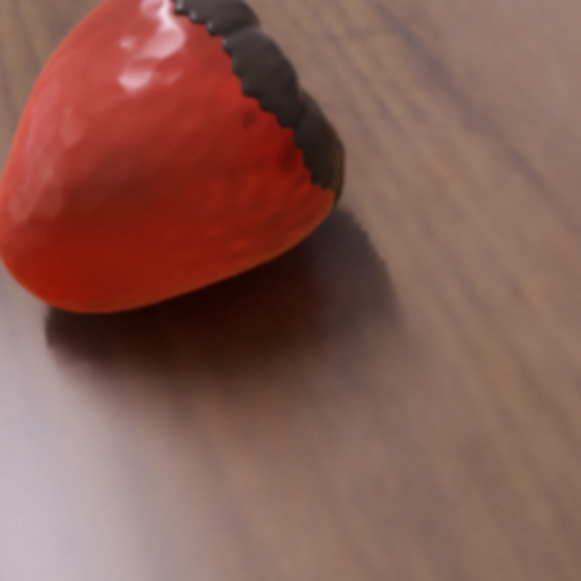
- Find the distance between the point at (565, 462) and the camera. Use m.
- 0.121 meters.
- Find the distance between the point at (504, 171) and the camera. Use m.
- 0.157 meters.
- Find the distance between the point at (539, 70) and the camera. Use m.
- 0.174 meters.
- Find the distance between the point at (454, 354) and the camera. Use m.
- 0.133 meters.
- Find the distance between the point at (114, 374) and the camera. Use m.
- 0.133 meters.
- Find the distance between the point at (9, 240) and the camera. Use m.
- 0.124 meters.
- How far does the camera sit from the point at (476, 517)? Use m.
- 0.116 meters.
